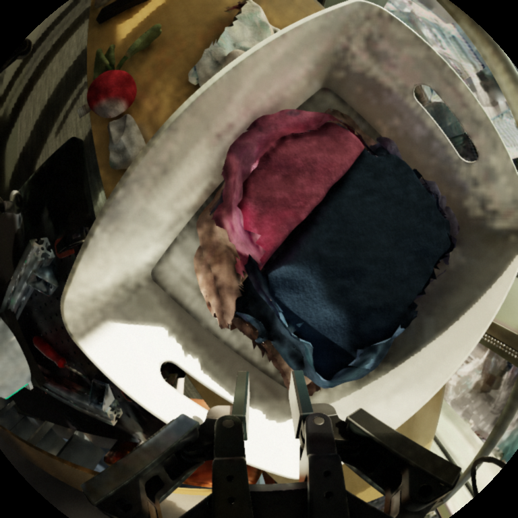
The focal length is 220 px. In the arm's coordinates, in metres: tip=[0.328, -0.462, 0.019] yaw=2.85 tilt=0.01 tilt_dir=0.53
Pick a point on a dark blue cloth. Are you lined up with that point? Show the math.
Dark blue cloth: pixel (356, 230)
Where the gripper would land: (265, 314)
Gap right in the picture ≈ 0.070 m
Gap up in the picture ≈ 0.092 m
Picture right, in the arm's axes = (cos(yaw), sin(yaw)) = (cos(2.85), sin(2.85)) = (-0.958, 0.287)
Picture up, in the arm's axes = (-sin(yaw), cos(yaw)) = (-0.287, -0.958)
Move = gap right × picture right + gap up × picture up = 0.070 × (-0.958, 0.287) + 0.092 × (-0.287, -0.958) = (-0.093, -0.068) m
Goal = tip + move = (0.328, -0.462) + (-0.093, -0.068) = (0.235, -0.530) m
Length of the move = √((-0.093)² + (-0.068)²) = 0.115 m
Lined up (within 0.02 m)? 0.115 ≥ 0.02, so no
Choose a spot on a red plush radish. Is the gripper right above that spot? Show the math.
Red plush radish: pixel (117, 92)
Where the gripper would land: (265, 314)
Gap right in the picture ≈ -0.190 m
Gap up in the picture ≈ 0.277 m
Picture right, in the arm's axes = (cos(yaw), sin(yaw)) = (cos(2.85), sin(2.85)) = (-0.958, 0.287)
Picture up, in the arm's axes = (-sin(yaw), cos(yaw)) = (-0.287, -0.958)
Move = gap right × picture right + gap up × picture up = -0.190 × (-0.958, 0.287) + 0.277 × (-0.287, -0.958) = (0.103, -0.320) m
Goal = tip + move = (0.328, -0.462) + (0.103, -0.320) = (0.431, -0.782) m
Length of the move = √(0.103² + (-0.320)²) = 0.336 m
Lined up (within 0.02 m)? 0.336 ≥ 0.02, so no
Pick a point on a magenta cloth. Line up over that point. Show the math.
Magenta cloth: pixel (255, 218)
Where the gripper would land: (265, 314)
Gap right in the picture ≈ -0.009 m
Gap up in the picture ≈ 0.101 m
Picture right, in the arm's axes = (cos(yaw), sin(yaw)) = (cos(2.85), sin(2.85)) = (-0.958, 0.287)
Picture up, in the arm's axes = (-sin(yaw), cos(yaw)) = (-0.287, -0.958)
Move = gap right × picture right + gap up × picture up = -0.009 × (-0.958, 0.287) + 0.101 × (-0.287, -0.958) = (-0.020, -0.099) m
Goal = tip + move = (0.328, -0.462) + (-0.020, -0.099) = (0.308, -0.561) m
Length of the move = √((-0.020)² + (-0.099)²) = 0.101 m
Lined up to begin with (within 0.02 m)? 0.101 ≥ 0.02, so no
